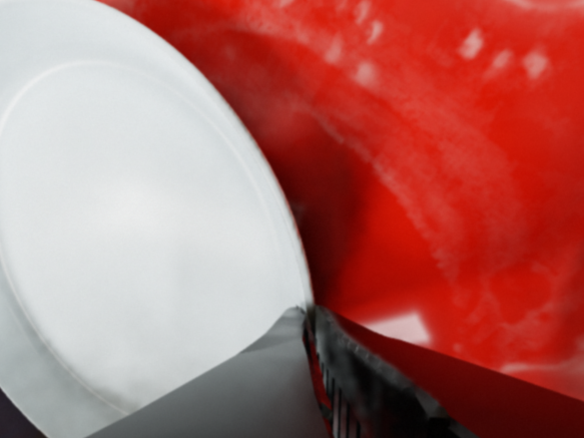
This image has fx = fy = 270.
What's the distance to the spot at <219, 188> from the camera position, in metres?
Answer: Roughly 0.087 m
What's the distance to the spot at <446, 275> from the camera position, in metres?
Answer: Roughly 0.073 m
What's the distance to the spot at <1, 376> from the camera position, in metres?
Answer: Roughly 0.131 m
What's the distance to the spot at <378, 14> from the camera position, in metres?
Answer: Roughly 0.063 m
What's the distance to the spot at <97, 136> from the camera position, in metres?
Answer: Roughly 0.098 m
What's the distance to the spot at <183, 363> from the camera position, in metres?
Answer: Roughly 0.113 m
